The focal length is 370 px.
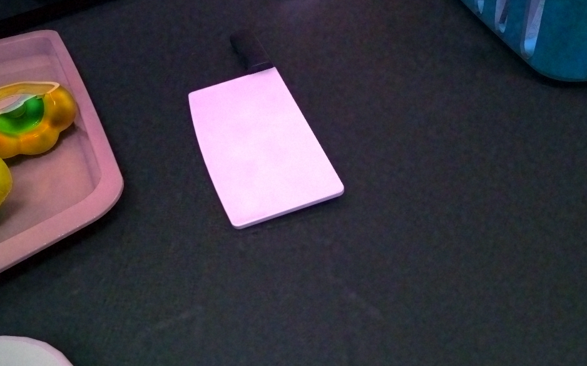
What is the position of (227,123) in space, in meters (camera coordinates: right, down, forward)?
(-0.033, -0.030, 0.184)

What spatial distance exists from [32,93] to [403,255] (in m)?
0.185

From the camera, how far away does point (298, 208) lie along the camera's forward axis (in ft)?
0.467

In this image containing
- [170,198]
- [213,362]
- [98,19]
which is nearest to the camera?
[213,362]

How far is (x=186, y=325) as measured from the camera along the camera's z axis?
116 millimetres

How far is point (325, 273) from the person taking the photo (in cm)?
12.7

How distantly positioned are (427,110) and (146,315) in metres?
0.157

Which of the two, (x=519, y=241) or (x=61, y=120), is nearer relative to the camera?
(x=519, y=241)

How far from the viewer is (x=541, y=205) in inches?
5.62

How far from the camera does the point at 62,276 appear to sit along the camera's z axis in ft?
0.429

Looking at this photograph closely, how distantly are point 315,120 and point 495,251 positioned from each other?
100 mm

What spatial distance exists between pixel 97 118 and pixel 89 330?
0.341 ft

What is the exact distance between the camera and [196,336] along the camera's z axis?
0.113 m

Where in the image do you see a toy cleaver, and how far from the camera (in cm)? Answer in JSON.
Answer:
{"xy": [277, 172], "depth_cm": 15.5}

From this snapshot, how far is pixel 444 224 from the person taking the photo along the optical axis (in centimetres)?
13.9

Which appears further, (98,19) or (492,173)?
(98,19)

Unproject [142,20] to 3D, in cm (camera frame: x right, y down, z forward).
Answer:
(-12.5, -13.5, 30.4)

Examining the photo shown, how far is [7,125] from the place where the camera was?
16.6 cm
